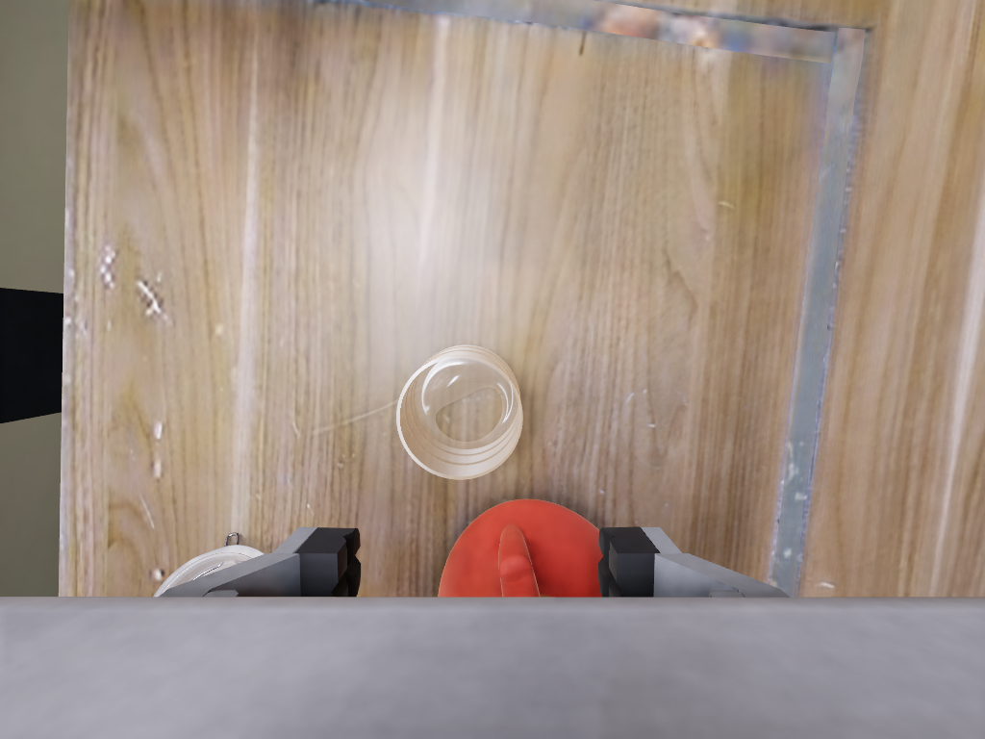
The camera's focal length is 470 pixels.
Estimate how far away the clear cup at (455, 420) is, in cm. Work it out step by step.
Physical span ≈ 6.8 cm
Edges: (415, 461), (509, 367)
Span in pixels = √((509 − 415)² + (461 − 367)²) = 133 px
Depth = focal length × physical span ÷ span in pixels = 470 × 6.8 ÷ 133 = 24.0 cm
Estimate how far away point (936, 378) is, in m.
0.296
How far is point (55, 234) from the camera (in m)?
1.131
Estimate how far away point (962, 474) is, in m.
0.301
